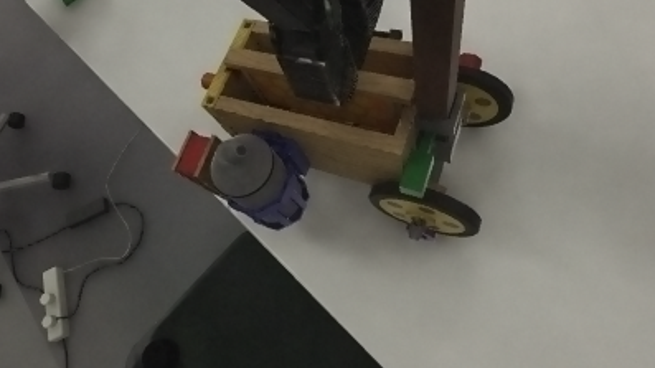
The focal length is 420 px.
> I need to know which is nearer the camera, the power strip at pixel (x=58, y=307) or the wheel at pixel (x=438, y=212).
the wheel
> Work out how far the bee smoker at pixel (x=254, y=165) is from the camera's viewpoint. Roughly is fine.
10 inches
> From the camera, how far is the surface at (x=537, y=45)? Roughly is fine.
15 inches
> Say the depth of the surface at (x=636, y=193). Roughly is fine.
13 inches
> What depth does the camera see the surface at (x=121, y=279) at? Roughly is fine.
50 inches
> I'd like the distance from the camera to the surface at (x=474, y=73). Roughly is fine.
12 inches
